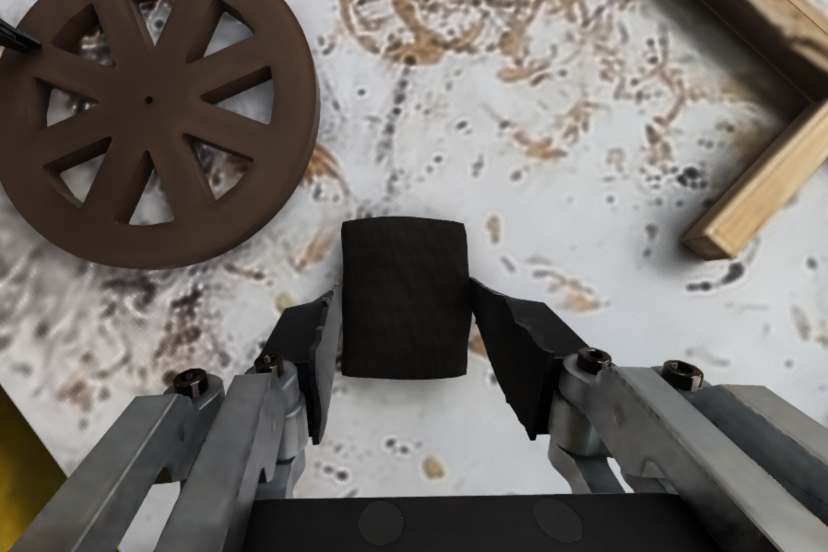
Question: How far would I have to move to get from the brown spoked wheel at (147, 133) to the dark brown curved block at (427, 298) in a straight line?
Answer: Approximately 4.8 inches.

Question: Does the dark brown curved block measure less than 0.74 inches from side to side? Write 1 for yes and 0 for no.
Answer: 0

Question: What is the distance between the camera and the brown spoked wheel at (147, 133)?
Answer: That's 5.4 inches.

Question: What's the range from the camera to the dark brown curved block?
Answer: It's about 4.9 inches away.

